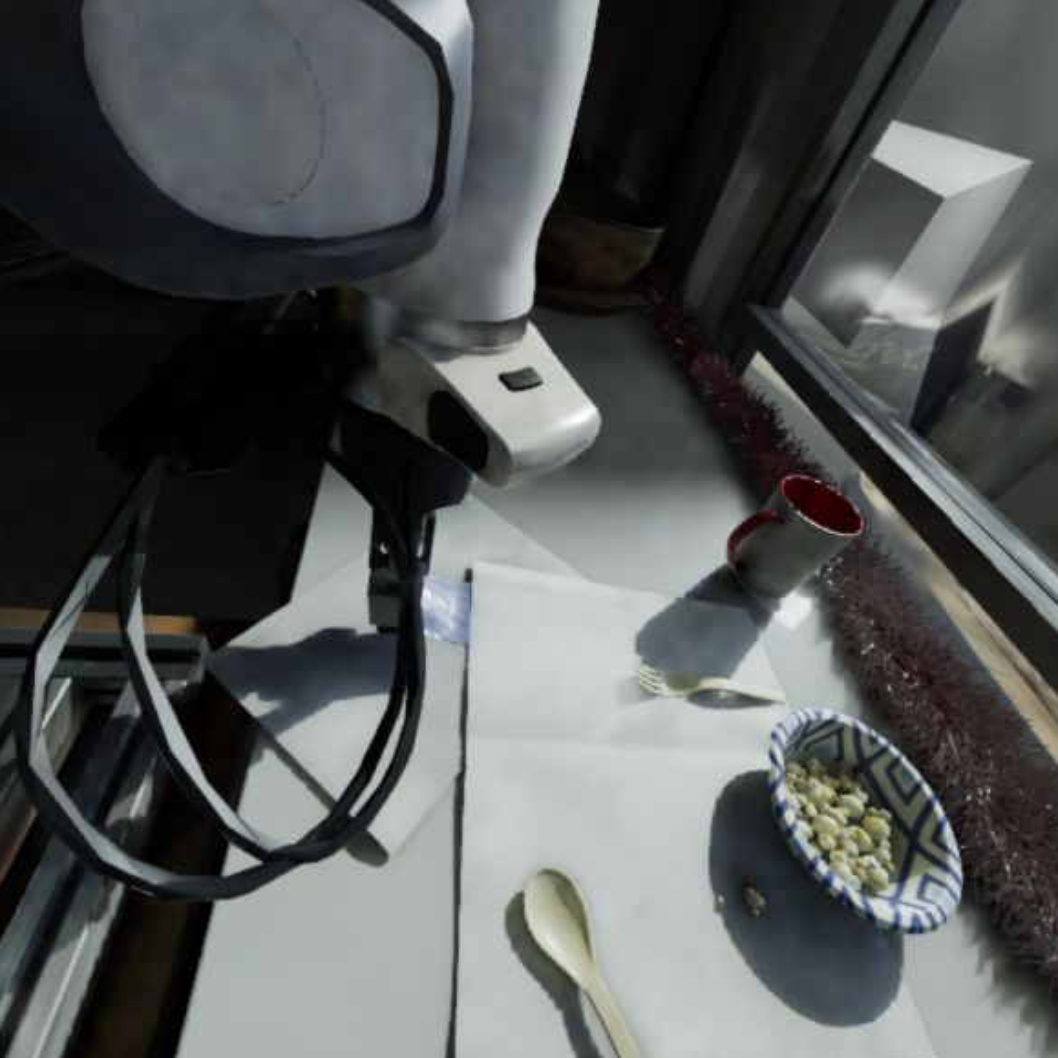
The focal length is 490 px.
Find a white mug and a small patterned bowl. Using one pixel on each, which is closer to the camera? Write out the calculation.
White mug: at (766, 549), depth ≈ 49.1 cm
Small patterned bowl: at (879, 764), depth ≈ 39.1 cm
Comparison: 39.1 < 49.1
Closer: small patterned bowl
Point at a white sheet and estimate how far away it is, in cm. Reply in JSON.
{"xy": [695, 770], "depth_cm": 37.1}
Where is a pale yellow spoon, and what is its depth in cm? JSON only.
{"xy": [552, 907], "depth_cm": 28.7}
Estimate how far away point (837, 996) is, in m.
0.299
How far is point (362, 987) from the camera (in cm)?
24.6
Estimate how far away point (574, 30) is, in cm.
14.0
